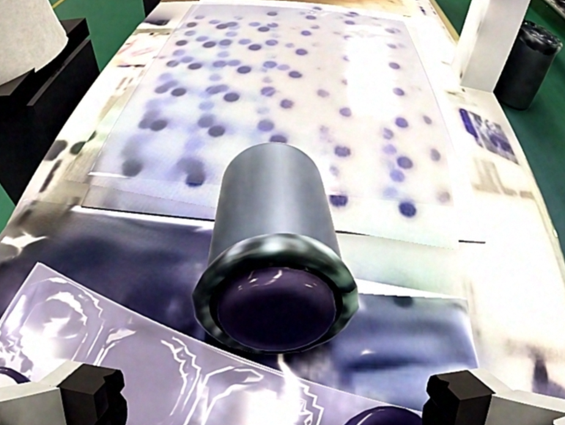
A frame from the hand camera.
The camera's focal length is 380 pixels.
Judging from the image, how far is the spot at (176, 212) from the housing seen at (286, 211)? 114 millimetres
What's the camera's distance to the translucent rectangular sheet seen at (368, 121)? 300 millimetres
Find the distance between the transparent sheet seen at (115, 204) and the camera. 242 millimetres
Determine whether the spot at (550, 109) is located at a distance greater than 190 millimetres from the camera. yep
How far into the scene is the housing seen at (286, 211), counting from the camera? 151 millimetres
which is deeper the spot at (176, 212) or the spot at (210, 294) the spot at (176, 212)
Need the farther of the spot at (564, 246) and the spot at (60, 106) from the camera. the spot at (60, 106)
